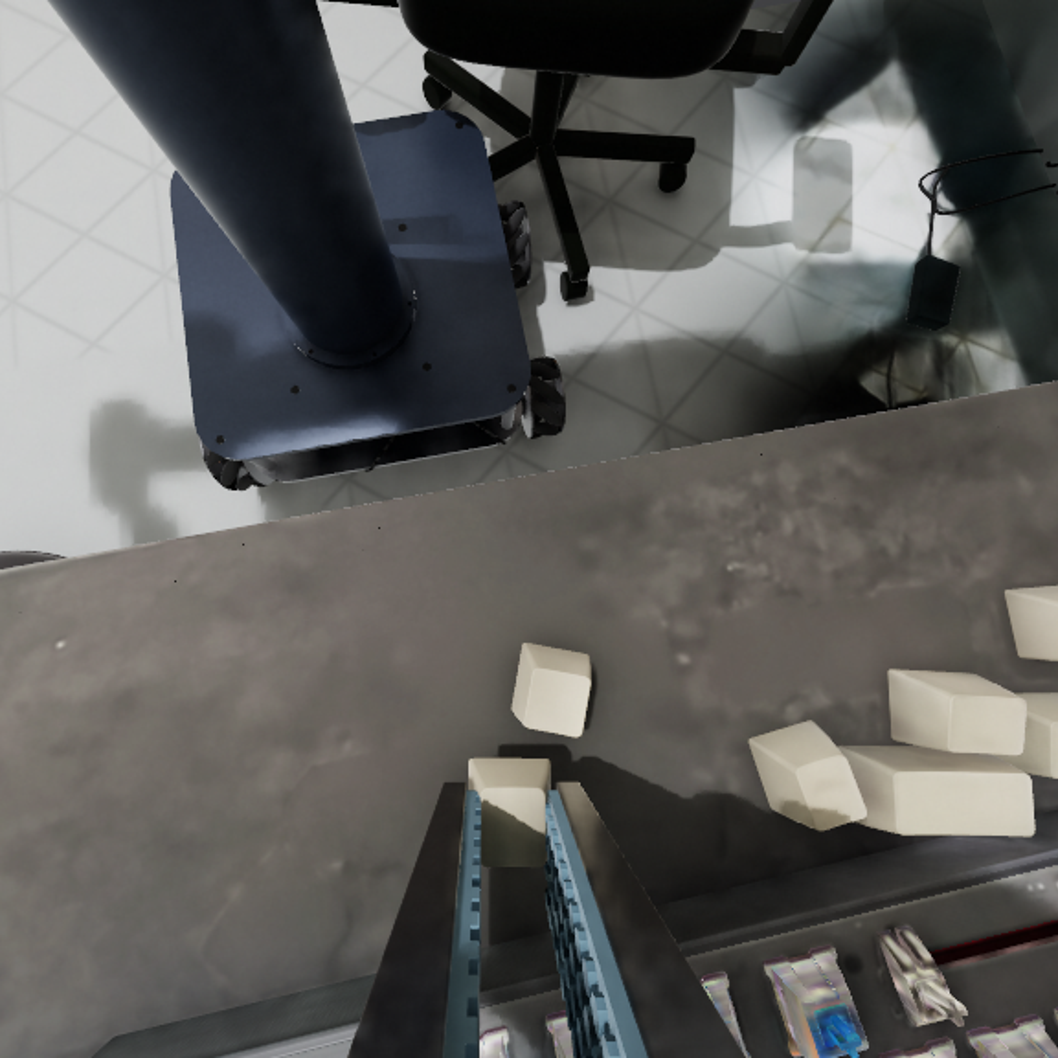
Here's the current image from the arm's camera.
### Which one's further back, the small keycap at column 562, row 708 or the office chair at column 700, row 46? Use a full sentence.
Of the pair the small keycap at column 562, row 708 and the office chair at column 700, row 46, the one farther out is the office chair.

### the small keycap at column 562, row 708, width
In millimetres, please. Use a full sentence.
Width-wise, the small keycap at column 562, row 708 comes in at 18 millimetres.

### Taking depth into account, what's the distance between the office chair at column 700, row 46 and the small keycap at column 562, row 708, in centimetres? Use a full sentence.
The distance separating the office chair at column 700, row 46 and the small keycap at column 562, row 708 is roughly 78 centimetres.

